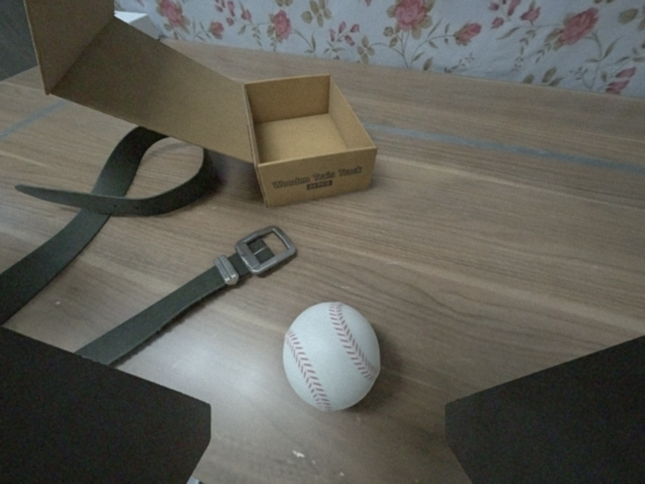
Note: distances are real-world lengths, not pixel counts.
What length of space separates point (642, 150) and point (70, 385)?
25.55 inches

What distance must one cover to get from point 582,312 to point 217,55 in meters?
0.827

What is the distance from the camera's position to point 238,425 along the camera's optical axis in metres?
0.172

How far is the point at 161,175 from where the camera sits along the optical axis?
1.071 ft

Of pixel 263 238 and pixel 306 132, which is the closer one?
pixel 263 238

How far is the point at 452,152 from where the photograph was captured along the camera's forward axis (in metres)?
0.351

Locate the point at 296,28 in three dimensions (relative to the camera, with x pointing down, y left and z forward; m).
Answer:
(-0.506, 0.061, 0.528)

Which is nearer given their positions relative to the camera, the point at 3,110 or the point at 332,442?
the point at 332,442

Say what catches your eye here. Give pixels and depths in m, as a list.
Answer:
- white baseball [338,362]: 0.134 m
- brown cardboard box [147,76]: 0.222 m
- black belt [112,184]: 0.300 m

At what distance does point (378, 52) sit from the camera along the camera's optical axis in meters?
0.523

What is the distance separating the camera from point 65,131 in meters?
0.388

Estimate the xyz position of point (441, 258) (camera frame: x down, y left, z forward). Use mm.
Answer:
(18, -133, 250)

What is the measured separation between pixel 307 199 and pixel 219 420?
23.8 centimetres

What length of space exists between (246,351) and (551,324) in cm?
28.6

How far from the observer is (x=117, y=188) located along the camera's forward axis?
0.302 metres

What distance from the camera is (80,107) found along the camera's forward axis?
16.96 inches

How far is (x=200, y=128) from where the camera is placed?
0.222 m

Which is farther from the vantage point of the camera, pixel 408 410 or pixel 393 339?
pixel 393 339
